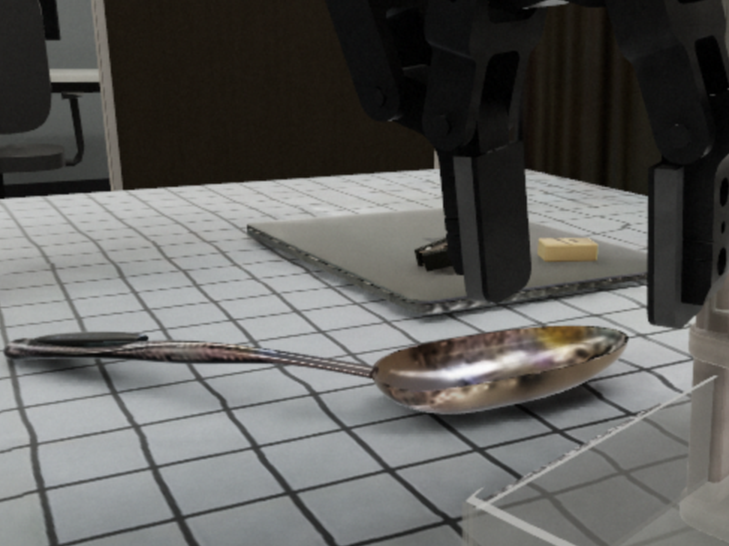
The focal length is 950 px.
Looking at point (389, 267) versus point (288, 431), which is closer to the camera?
point (288, 431)

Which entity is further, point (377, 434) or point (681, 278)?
point (377, 434)

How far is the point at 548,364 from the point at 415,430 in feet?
0.27

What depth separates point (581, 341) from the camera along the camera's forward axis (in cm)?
45.5

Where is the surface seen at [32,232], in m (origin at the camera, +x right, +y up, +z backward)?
(-0.266, 0.032, -0.869)

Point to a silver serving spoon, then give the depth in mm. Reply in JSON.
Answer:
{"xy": [572, 361], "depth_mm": 449}

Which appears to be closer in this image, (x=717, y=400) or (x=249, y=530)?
(x=717, y=400)

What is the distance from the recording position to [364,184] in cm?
111.1

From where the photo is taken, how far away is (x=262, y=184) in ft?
3.68

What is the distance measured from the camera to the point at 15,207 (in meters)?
1.00

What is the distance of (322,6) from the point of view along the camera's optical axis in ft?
4.73

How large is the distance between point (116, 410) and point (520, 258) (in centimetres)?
26.2

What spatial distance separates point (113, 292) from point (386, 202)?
383 mm

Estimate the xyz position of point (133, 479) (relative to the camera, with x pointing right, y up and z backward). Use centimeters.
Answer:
(-8.2, -7.7, -38.0)

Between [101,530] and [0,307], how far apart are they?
1.063 ft

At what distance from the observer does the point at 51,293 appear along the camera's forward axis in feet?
2.17

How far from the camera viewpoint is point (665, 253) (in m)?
0.20

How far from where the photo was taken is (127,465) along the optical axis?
39.2 centimetres
